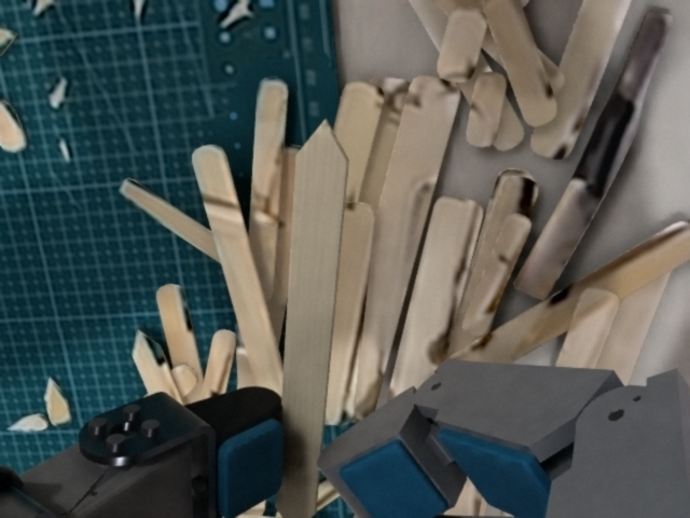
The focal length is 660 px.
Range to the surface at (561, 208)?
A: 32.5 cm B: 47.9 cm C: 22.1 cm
C

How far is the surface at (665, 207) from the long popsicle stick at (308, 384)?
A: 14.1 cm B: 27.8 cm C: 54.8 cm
A

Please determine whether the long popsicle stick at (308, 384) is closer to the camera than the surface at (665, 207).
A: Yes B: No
A

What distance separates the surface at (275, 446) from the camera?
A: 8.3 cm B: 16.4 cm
B

